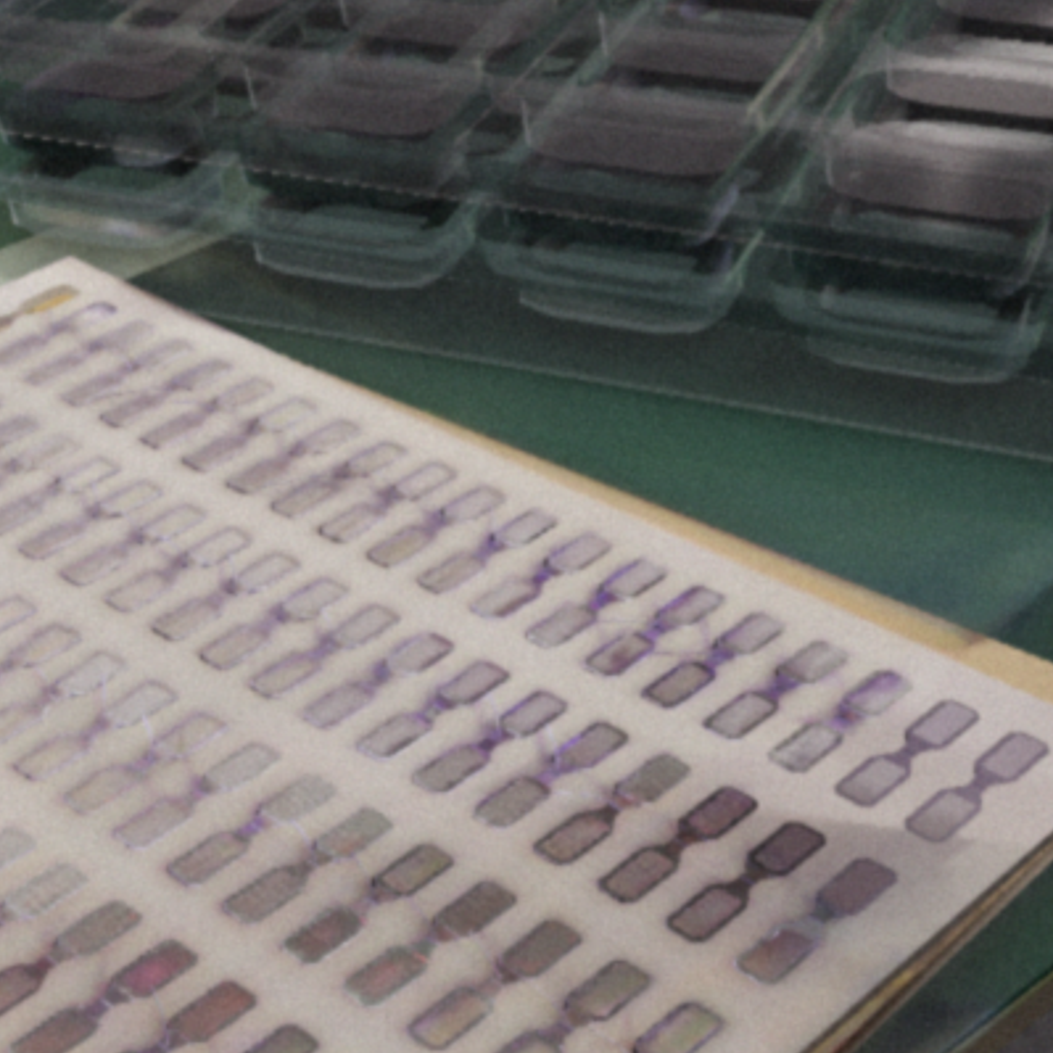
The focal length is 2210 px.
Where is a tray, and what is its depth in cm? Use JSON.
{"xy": [808, 383], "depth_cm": 50.6}
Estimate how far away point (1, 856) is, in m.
0.40
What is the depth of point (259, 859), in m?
0.39
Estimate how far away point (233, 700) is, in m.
0.43
